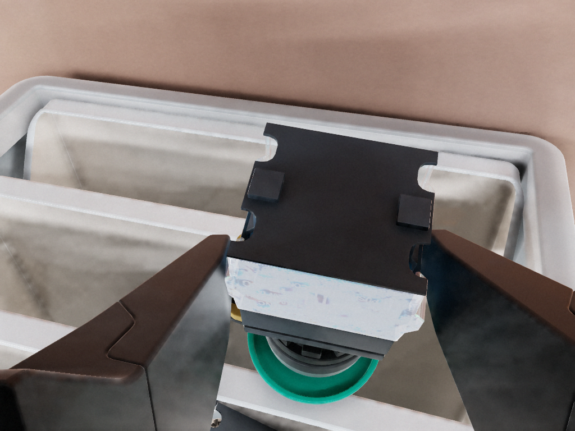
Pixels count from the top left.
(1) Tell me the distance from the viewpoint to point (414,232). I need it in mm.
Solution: 90 millimetres
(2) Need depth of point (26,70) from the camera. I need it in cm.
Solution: 32.6 centimetres
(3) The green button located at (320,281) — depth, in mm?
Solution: 88 millimetres
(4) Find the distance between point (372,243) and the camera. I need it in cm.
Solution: 8.8 centimetres
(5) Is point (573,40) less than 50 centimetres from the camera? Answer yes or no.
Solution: Yes
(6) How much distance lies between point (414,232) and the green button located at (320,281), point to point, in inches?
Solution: 0.7 inches
